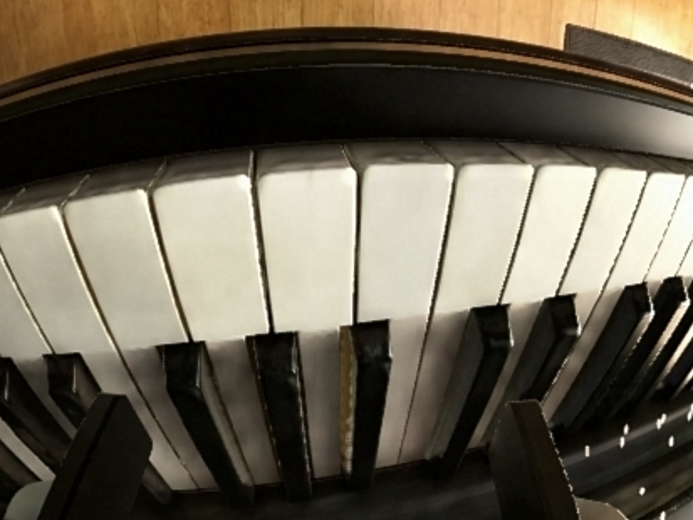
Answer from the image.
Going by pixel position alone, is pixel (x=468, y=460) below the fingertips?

yes

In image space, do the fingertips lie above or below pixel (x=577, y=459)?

above

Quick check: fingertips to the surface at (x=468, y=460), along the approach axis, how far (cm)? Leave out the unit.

3.7

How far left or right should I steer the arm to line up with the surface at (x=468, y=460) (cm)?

right by 6.6

